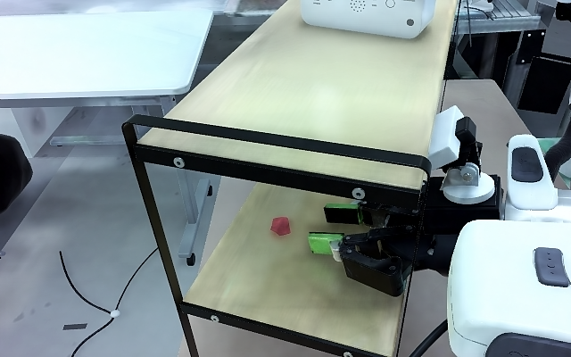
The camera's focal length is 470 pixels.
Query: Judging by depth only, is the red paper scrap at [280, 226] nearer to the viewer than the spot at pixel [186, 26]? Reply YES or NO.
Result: YES
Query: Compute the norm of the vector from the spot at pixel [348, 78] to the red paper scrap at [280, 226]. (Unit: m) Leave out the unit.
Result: 0.19
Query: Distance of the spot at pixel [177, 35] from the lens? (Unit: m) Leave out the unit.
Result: 1.50
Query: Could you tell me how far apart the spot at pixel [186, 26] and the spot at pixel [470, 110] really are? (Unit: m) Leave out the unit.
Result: 0.97
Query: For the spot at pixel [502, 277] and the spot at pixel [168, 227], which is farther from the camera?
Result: spot at pixel [168, 227]
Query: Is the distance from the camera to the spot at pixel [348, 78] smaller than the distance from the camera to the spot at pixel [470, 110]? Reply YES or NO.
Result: YES
